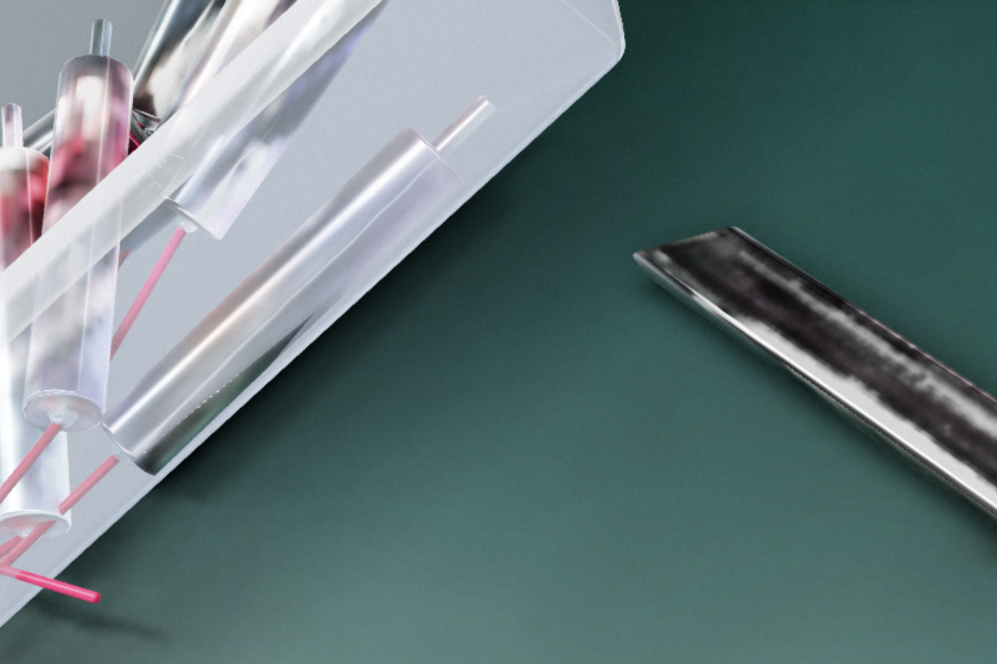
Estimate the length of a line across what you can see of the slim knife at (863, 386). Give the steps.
True size ≈ 1.2 cm
Edges: (842, 417), (901, 335)
Apparent size = √((901 - 842)² + (417 - 335)²) = 101 px
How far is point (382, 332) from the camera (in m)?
0.289
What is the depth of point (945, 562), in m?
0.224
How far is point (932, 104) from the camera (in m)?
0.260
